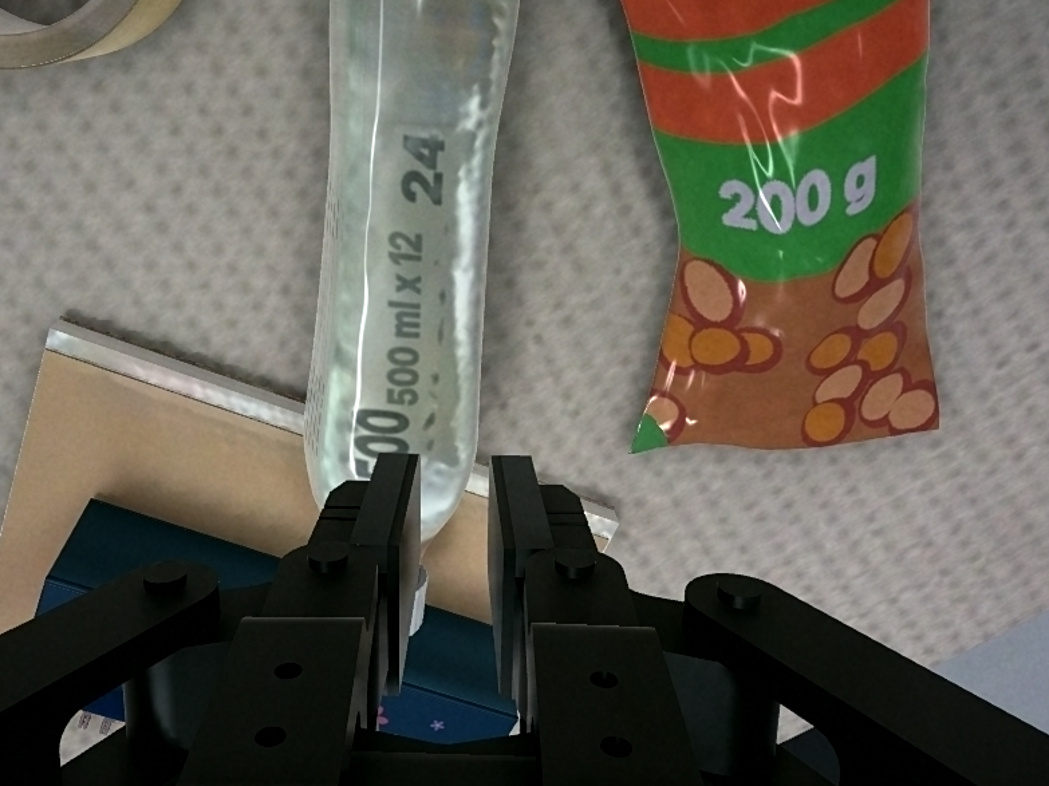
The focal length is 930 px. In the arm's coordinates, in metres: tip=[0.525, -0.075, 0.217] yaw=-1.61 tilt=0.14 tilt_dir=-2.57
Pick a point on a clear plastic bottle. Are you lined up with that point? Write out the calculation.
Clear plastic bottle: at (433, 164)
Spot straight below the gripper: (428, 302)
Gap right in the picture ~ 0.001 m
Gap up in the picture ~ 0.039 m
Picture right, in the arm's axes = (cos(yaw), sin(yaw)) = (cos(-1.61), sin(-1.61)) = (-0.039, -0.999)
Picture up, in the arm's axes = (-sin(yaw), cos(yaw)) = (0.999, -0.039)
Move = gap right * picture right + gap up * picture up = 0.001 * (-0.039, -0.999) + 0.039 * (0.999, -0.039) = (0.039, -0.003) m
New position = tip + move = (0.525, -0.075) + (0.039, -0.003) = (0.564, -0.078) m
Length of the move = sqrt(0.039**2 + (-0.003)**2) = 0.039 m
Lined up (within 0.02 m)? 0.039 >= 0.02, so no
